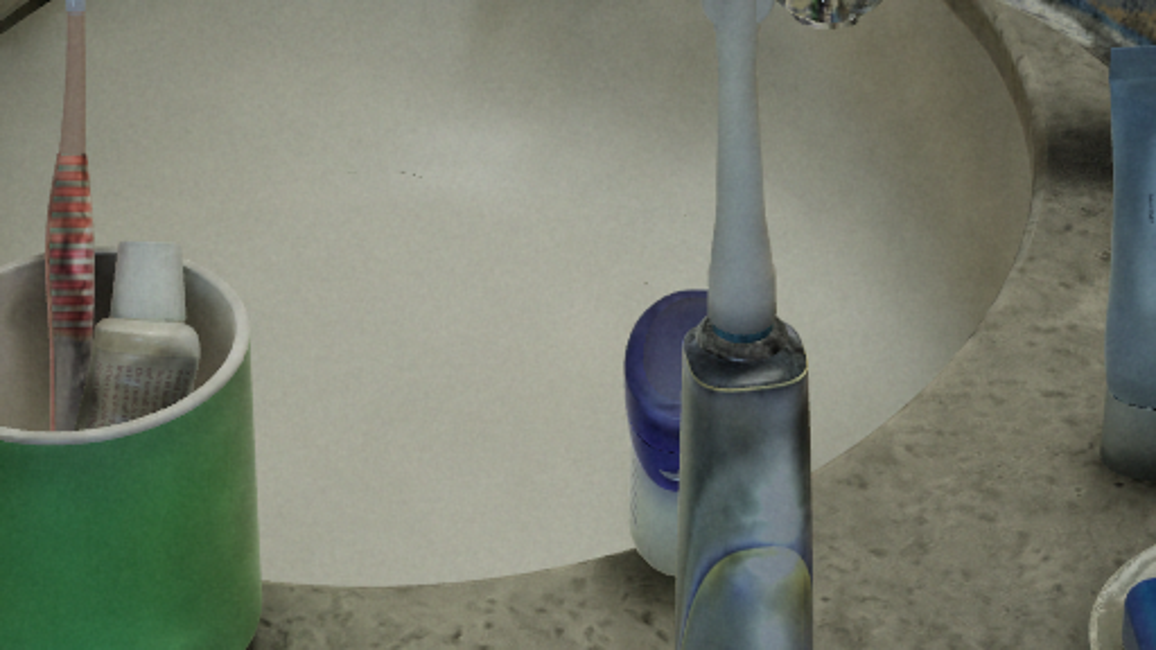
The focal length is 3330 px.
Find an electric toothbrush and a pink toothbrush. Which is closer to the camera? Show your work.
Electric toothbrush: at (741, 540), depth ≈ 59.6 cm
Pink toothbrush: at (73, 276), depth ≈ 76.6 cm
Comparison: 59.6 < 76.6
Closer: electric toothbrush
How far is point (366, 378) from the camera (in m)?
1.102
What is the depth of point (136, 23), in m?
1.143
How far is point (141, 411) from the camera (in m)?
0.763
